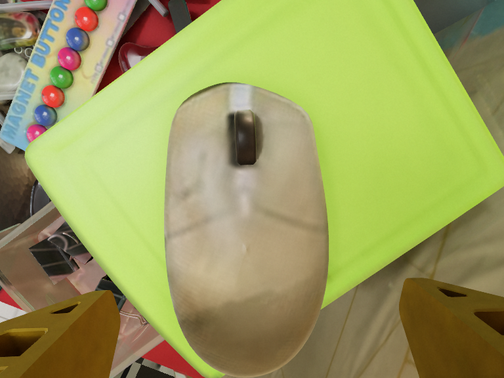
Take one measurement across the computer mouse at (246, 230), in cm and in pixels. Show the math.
True size ≈ 6.0 cm
Edges: (164, 230), (328, 230)
Size in the image = 328 - 164 = 164 px
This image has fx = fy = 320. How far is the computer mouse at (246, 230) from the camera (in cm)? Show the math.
Depth = focal length · true size / size in the image = 320 · 6.0 / 164 = 11.7 cm
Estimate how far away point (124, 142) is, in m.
0.135
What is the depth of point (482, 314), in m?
0.070
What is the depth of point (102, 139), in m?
0.134
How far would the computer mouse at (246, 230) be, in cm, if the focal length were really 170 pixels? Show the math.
Depth = focal length · true size / size in the image = 170 · 6.0 / 164 = 6.2 cm
